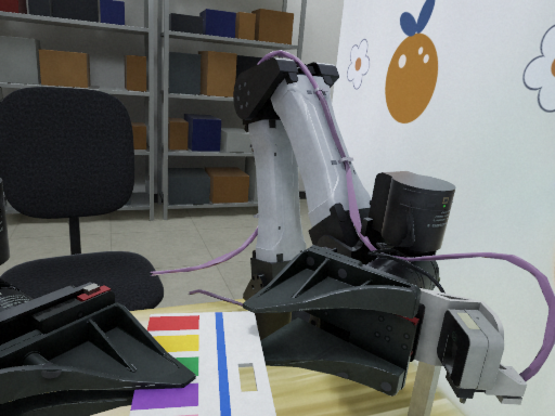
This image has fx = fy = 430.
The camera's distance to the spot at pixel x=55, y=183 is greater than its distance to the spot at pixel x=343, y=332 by 42.2 inches.
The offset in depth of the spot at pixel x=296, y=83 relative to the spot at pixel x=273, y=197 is -3.1 inches.
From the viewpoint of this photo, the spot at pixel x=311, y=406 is 21.8 inches away.
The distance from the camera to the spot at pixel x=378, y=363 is 13.0 inches.
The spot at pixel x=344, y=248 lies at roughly 17.3 inches from the camera.
